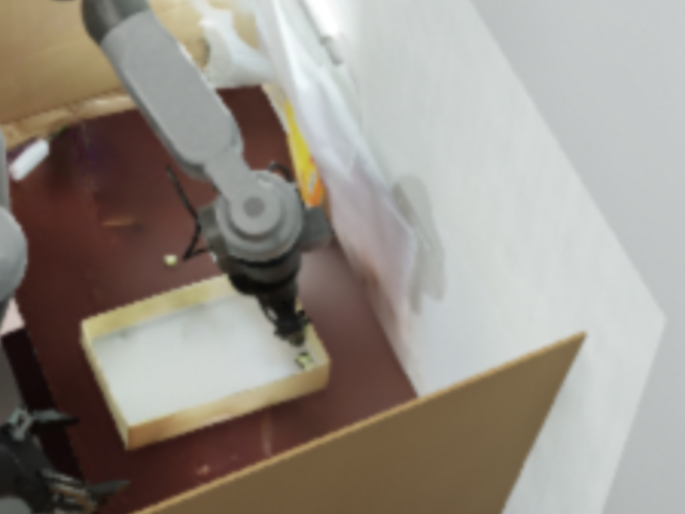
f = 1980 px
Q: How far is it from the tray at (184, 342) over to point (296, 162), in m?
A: 0.30m
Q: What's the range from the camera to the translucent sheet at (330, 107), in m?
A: 2.34m
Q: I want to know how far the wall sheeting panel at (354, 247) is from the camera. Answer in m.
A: 2.40m
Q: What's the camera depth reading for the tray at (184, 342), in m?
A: 2.34m
